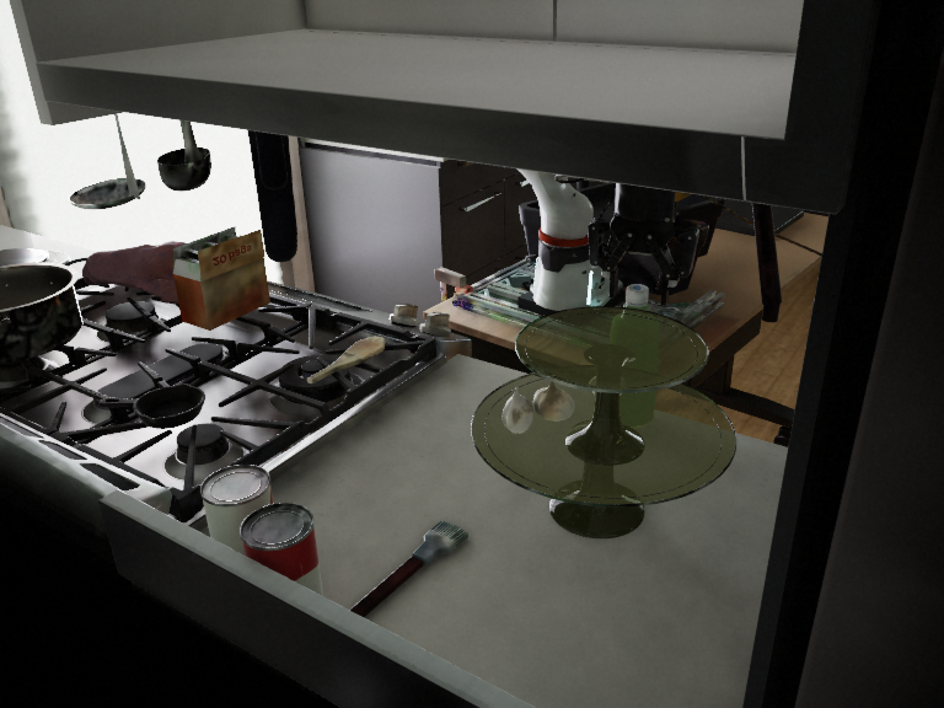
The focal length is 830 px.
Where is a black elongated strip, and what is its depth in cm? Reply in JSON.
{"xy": [279, 210], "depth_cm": 94.8}
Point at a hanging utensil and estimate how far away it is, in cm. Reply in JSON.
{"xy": [91, 198], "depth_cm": 86.6}
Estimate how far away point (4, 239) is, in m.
2.023
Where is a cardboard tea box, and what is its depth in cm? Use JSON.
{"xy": [224, 274], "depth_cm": 140.4}
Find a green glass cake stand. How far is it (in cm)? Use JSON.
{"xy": [656, 355], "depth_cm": 89.0}
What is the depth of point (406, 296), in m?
2.998
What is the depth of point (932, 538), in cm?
42.1
